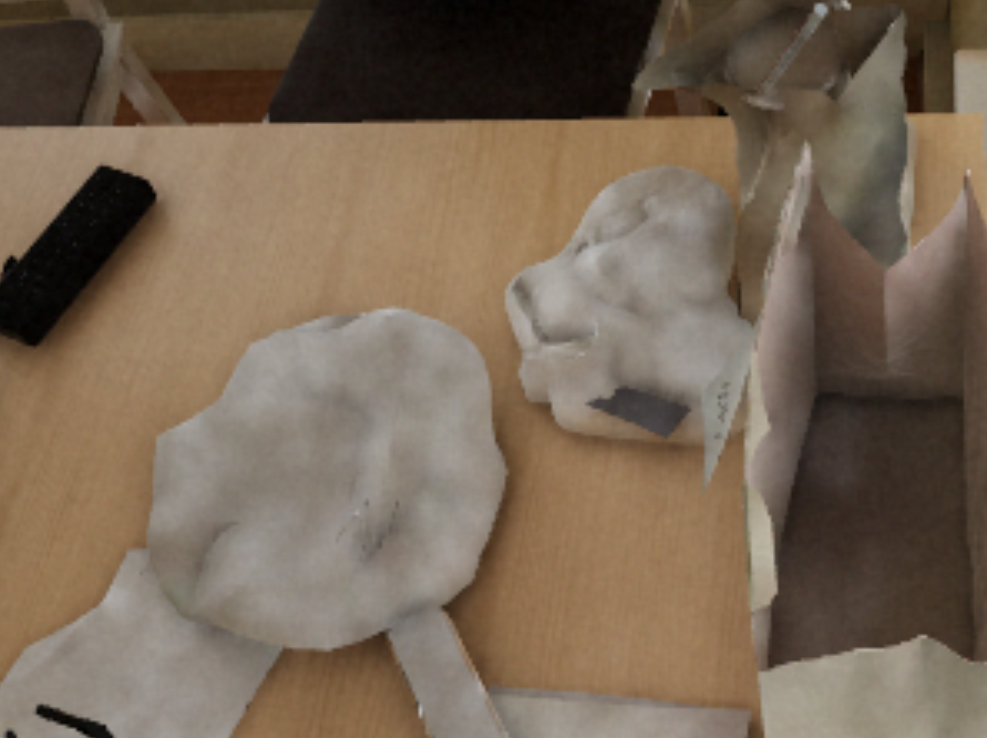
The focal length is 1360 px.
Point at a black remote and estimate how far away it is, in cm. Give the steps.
Position in the image: (61, 241)
Edge pixels: (0, 335), (135, 176)
Size in the image = sqrt((135 - 0)^2 + (335 - 176)^2) = 209 px
Physical size: about 16.5 cm
Depth = focal length * physical size / size in the image = 1360 * 16.5 / 209 = 107.4 cm
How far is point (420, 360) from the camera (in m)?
0.887
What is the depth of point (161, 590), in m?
0.906
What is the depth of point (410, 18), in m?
1.576
